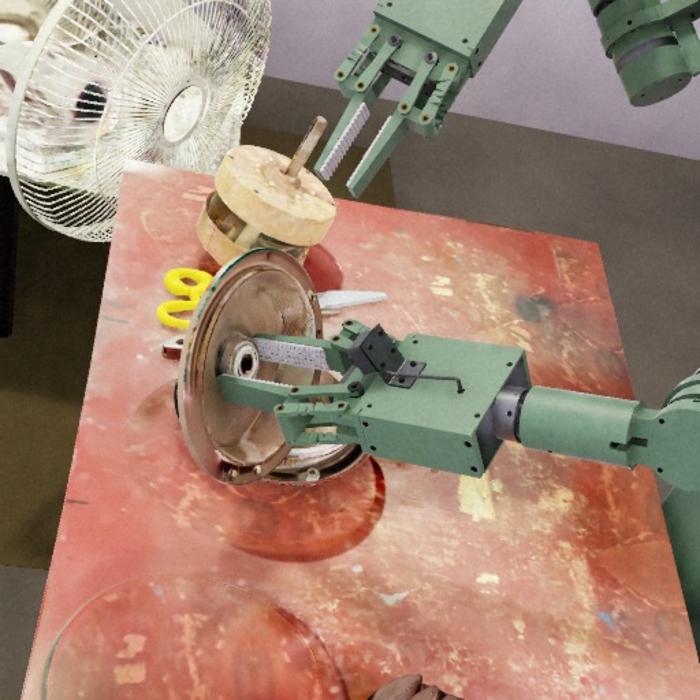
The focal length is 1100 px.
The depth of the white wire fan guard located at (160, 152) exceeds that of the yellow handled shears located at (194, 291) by 0.35 meters.
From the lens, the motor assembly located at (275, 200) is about 1.13 meters away.
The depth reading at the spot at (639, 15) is 1.14 meters.
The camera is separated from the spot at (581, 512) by 1.06 meters.
